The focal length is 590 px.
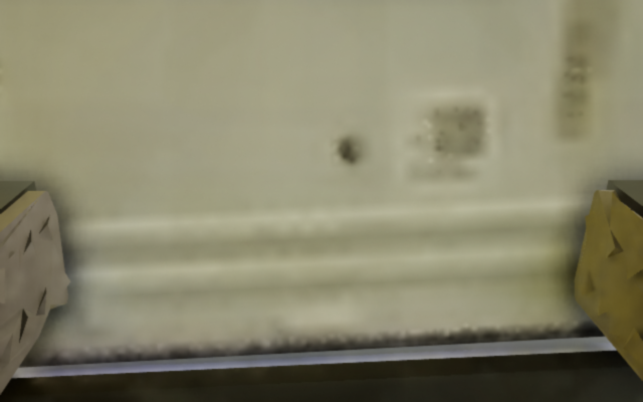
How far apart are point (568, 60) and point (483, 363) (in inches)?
1.59

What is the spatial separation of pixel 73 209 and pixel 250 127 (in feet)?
0.08

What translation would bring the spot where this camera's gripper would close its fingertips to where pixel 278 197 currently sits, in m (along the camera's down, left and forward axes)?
(-0.006, 0.006, 0.005)

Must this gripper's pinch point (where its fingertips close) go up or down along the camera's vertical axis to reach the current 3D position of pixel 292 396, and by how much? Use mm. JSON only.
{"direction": "down", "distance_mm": 19}

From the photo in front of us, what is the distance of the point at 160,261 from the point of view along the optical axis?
0.247 feet

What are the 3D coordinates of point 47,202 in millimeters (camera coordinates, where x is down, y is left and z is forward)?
(0, 31, 67)

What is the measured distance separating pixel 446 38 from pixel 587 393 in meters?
0.05

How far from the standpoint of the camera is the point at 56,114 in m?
0.08

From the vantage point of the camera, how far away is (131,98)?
0.08 metres

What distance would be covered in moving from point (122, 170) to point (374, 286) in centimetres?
3.6

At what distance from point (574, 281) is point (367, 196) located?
2.9 cm

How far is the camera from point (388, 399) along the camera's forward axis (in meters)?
0.07

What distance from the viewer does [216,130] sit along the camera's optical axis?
7.6 cm

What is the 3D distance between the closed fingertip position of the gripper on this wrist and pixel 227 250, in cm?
1.3

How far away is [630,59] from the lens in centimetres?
7.7

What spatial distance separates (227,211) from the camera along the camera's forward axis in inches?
2.98

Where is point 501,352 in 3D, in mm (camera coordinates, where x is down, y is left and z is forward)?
(19, -23, 75)

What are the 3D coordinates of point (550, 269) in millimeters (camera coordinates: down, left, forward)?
(9, -30, 76)

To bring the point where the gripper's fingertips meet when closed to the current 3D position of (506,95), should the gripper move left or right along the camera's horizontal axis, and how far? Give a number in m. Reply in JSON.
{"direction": "right", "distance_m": 0.024}

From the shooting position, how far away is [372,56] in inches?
3.02

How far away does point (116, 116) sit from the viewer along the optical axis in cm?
7.6
